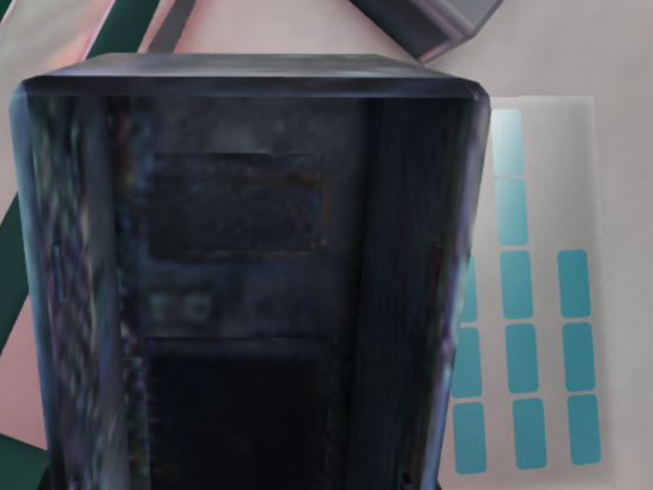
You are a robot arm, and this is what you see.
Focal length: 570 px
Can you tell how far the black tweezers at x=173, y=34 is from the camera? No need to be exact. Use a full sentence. The estimated depth of the black tweezers at x=173, y=34 from the camera is 24 centimetres.
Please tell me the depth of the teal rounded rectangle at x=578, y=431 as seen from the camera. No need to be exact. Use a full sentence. From the lens, the teal rounded rectangle at x=578, y=431 is about 31 centimetres away.
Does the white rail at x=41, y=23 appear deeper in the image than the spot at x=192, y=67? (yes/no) Yes
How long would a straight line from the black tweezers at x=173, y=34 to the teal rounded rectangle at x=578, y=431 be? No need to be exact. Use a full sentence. From the black tweezers at x=173, y=34 to the teal rounded rectangle at x=578, y=431 it is 27 centimetres.
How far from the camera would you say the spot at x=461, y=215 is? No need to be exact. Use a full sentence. Relative to the camera, the spot at x=461, y=215 sits at a depth of 7 centimetres.
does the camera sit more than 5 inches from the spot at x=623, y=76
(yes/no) Yes
